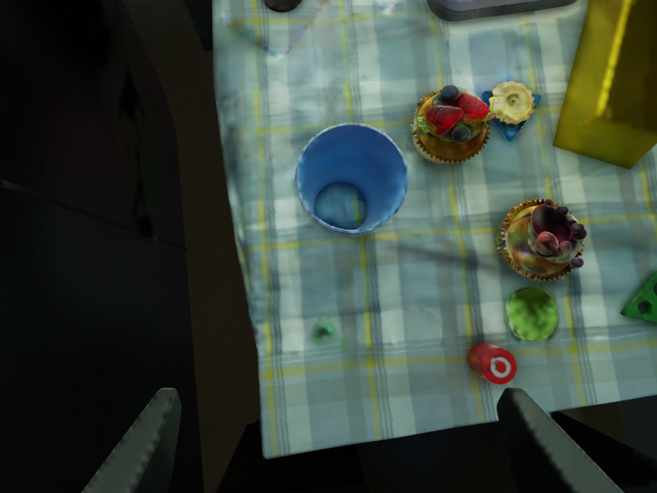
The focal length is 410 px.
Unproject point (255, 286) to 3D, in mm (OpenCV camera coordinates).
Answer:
(-67, 36, 369)

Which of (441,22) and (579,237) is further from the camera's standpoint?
(441,22)

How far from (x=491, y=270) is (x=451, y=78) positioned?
18.7 cm

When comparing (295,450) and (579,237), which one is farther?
(295,450)

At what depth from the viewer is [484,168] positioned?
0.389 m

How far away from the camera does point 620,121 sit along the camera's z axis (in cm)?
35.3

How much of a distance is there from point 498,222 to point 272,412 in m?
0.264

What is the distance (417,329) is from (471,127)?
0.178 m

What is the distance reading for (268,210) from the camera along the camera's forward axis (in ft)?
1.235

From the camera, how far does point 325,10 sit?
399 millimetres

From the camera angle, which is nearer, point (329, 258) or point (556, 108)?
point (329, 258)

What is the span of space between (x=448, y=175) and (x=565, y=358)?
0.623 ft

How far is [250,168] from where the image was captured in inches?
14.95

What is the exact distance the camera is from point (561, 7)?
410mm

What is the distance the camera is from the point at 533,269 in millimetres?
346

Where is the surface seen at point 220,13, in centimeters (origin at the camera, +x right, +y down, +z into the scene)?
(-10.9, -23.4, 39.4)

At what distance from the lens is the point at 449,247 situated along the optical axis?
37.5cm
